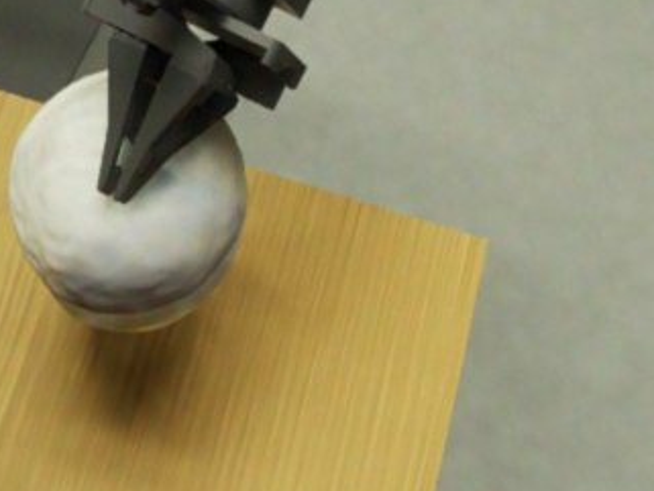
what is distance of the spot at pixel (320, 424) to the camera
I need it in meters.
Approximately 1.037 m.
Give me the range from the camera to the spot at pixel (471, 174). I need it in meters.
Approximately 1.967 m.
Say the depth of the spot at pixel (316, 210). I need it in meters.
Approximately 1.088 m.
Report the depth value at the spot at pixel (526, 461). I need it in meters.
Approximately 1.852 m.
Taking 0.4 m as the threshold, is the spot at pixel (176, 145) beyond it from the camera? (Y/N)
Y.
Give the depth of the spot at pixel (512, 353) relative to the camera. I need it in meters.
Approximately 1.895 m.
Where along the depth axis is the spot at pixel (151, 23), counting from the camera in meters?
Approximately 0.764 m.
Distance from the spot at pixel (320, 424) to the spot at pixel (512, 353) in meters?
Approximately 0.886 m.
